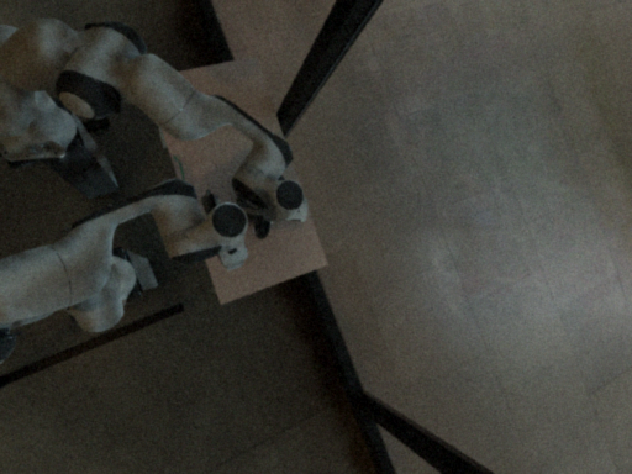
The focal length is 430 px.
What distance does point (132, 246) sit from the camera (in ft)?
6.727

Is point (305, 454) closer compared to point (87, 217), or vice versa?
point (87, 217)

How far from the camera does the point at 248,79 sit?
60.09 inches

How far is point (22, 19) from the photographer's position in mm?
2003

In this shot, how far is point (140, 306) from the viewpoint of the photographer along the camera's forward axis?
6.679 ft

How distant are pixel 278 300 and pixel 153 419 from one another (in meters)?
0.805

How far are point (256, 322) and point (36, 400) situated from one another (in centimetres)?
101.6

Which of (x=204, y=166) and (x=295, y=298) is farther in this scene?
(x=295, y=298)

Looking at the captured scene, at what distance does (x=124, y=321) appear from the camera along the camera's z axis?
6.595 feet

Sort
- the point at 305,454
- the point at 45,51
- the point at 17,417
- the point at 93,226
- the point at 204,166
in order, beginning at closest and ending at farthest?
the point at 93,226, the point at 45,51, the point at 204,166, the point at 17,417, the point at 305,454

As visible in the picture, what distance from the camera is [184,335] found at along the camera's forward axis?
208.1cm

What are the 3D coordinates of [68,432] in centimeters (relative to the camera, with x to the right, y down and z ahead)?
(-110.7, 87.5, 190.5)

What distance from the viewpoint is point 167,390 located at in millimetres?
2037

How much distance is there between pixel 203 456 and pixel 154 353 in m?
0.548

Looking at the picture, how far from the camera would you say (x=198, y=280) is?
6.962 feet

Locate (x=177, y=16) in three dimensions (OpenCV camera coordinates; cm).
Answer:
(-72.0, -114.3, 221.0)

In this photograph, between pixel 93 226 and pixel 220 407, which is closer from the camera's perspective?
pixel 93 226

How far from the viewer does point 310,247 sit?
1536 mm

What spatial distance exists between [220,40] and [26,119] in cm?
134.3

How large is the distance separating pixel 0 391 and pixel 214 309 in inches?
37.61

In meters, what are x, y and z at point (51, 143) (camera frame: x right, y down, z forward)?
(-0.784, -0.276, 1.262)

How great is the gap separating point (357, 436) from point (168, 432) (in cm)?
96.8

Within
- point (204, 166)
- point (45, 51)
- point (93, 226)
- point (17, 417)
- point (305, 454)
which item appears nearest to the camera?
point (93, 226)
